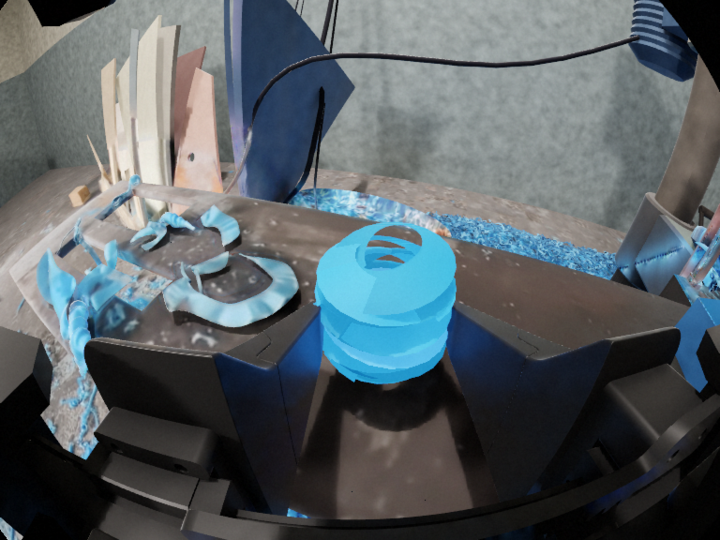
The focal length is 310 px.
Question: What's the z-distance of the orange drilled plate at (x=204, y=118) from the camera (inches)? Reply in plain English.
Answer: Roughly 32.4 inches from the viewpoint.

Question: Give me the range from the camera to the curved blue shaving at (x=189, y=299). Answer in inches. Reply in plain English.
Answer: Roughly 5.8 inches from the viewpoint.

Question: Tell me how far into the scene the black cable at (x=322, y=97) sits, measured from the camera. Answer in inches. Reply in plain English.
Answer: It's roughly 30.1 inches from the lens.

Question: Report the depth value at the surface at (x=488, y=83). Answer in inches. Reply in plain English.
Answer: Depth: 41.3 inches.

